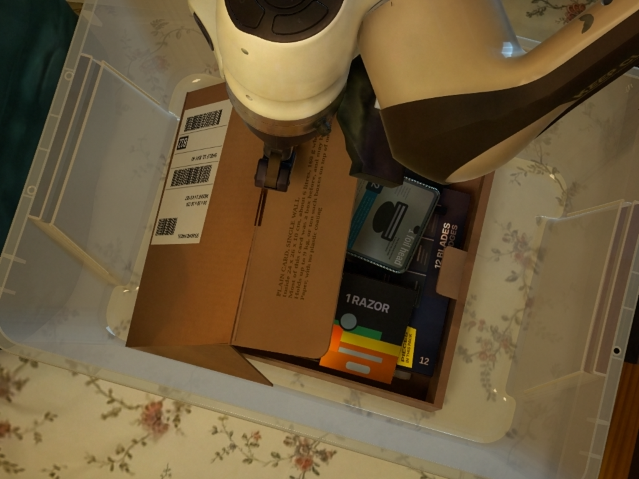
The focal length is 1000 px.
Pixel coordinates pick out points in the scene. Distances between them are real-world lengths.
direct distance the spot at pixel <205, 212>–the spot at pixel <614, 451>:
465 millimeters
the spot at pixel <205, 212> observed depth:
993 millimeters
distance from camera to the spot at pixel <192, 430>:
1091 millimeters
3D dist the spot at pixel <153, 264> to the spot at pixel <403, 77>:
520 millimeters
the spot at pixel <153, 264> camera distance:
1054 millimeters
